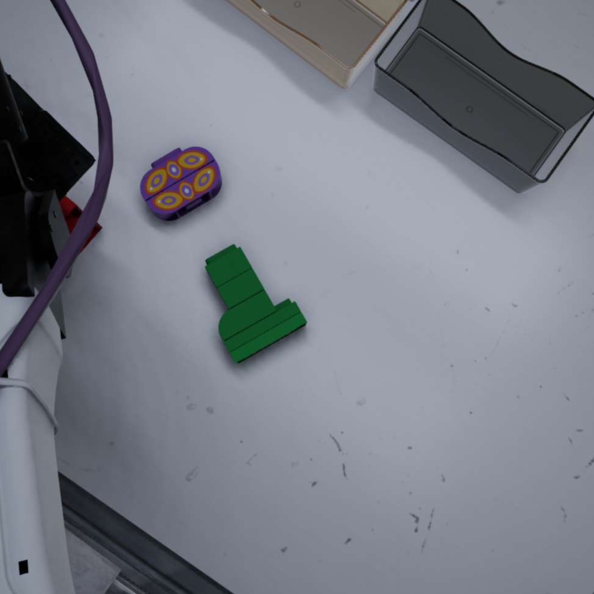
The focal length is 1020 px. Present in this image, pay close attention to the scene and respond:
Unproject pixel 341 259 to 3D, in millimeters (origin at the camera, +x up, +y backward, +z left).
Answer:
(31, -831, -36)

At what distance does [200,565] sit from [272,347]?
180 millimetres

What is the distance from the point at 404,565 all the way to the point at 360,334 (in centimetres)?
18.6

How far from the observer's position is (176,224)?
831 mm

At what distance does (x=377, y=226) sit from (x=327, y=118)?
98 mm

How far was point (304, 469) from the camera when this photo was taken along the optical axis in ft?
2.67

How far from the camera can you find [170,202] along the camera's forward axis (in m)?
0.80

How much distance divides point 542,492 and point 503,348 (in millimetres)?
118

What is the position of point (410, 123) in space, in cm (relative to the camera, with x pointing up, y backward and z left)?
(14.3, -84.4, -9.3)

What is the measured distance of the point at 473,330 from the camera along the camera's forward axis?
82.8cm

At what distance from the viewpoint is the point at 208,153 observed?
80.4 centimetres

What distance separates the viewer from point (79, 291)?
2.702 feet

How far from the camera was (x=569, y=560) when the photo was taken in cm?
81.1

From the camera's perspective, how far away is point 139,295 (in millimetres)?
824
